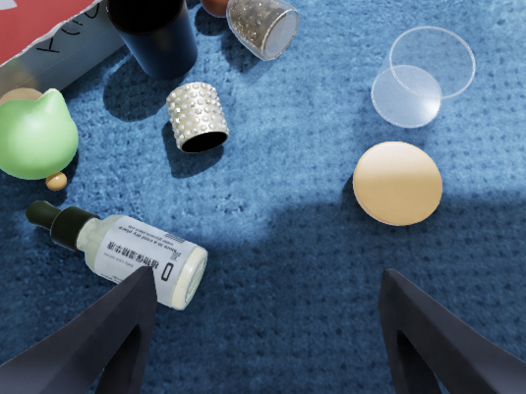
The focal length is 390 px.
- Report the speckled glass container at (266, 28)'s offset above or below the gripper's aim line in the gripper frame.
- Up: 5.2 centimeters.
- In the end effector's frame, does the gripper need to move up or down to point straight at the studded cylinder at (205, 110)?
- Up.
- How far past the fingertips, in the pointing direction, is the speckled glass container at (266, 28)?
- ~11.4 centimeters.
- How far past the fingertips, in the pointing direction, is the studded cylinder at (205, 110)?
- ~8.8 centimeters.
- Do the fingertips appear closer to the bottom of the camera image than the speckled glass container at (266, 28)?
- Yes.
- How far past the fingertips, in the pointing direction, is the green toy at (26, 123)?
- ~7.3 centimeters.
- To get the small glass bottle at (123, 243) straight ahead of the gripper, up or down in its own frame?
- Down.
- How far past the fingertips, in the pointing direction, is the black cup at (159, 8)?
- ~13.5 centimeters.
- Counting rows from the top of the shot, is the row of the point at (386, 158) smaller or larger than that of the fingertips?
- Smaller.
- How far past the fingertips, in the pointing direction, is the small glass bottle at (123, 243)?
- ~4.4 centimeters.
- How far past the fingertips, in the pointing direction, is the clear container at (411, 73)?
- ~12.5 centimeters.
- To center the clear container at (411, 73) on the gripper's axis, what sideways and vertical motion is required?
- Right: 7.7 centimeters, up: 2.8 centimeters.
